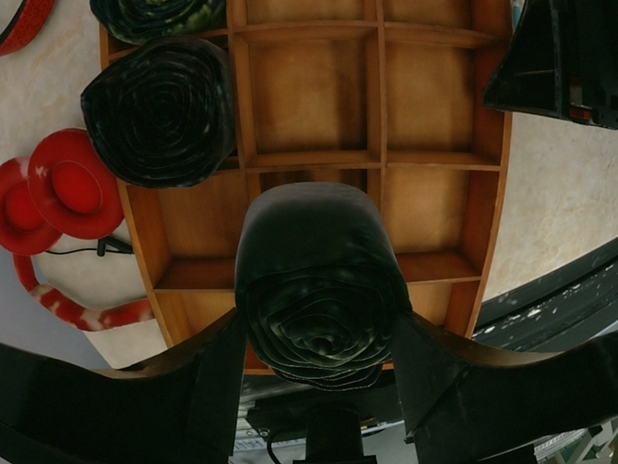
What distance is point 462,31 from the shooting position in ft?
0.49

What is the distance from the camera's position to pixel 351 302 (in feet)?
0.40

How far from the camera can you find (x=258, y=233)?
0.13 m

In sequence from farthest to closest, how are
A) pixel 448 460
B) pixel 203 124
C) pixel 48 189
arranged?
pixel 48 189
pixel 203 124
pixel 448 460

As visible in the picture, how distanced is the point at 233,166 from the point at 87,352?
38.7 centimetres

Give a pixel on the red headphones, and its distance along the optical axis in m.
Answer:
(83, 188), 0.196 m

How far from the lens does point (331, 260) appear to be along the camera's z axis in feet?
0.36

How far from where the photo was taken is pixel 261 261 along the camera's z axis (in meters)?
0.12

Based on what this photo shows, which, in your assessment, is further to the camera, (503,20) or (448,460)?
(503,20)

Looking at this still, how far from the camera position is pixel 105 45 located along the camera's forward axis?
0.15 metres

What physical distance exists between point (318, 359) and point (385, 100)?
0.468 ft

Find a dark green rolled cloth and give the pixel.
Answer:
(285, 300)

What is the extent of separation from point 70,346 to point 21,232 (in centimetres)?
21.5

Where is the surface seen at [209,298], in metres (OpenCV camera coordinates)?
(-0.090, 0.061, 0.277)

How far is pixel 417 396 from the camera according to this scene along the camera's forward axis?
96mm

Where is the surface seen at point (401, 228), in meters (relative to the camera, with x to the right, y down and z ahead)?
(0.074, -0.003, 0.249)

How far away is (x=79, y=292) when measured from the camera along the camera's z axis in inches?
11.23

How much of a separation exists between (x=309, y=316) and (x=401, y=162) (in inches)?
4.37

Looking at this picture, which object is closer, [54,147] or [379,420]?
[54,147]
